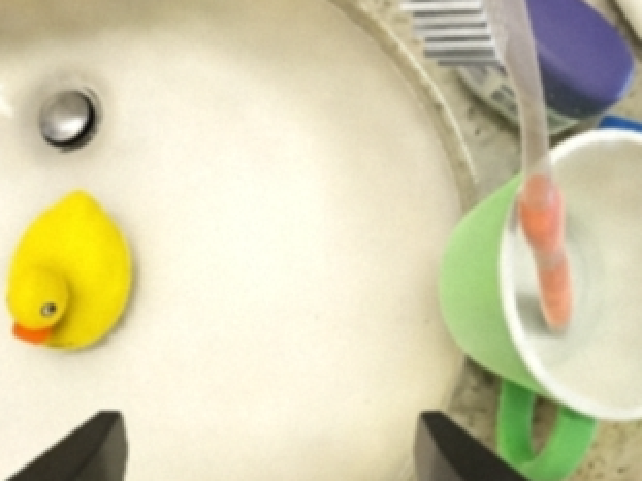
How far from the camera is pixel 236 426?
1.049ft

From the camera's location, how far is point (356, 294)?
1.043ft

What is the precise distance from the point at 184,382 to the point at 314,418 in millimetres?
79

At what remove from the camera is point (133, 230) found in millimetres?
359

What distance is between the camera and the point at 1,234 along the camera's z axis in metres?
0.349

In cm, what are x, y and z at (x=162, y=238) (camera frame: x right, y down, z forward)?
(-9.4, -0.2, 35.7)

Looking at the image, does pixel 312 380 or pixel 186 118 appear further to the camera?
pixel 186 118

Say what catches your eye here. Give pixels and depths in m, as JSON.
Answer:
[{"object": "yellow duck", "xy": [71, 285], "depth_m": 0.312}]

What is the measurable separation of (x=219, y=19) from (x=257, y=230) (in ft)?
0.420

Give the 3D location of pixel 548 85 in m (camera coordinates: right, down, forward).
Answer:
(0.075, -0.052, 0.190)

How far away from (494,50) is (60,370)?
32.4 centimetres

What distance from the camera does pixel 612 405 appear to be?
0.480 ft

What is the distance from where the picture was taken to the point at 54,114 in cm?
36.7

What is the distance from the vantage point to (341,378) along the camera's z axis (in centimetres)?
30.8

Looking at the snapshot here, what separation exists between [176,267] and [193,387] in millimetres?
71

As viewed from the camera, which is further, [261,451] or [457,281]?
[261,451]

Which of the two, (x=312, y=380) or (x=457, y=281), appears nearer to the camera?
(x=457, y=281)

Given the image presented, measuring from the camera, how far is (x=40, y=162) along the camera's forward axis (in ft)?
1.210
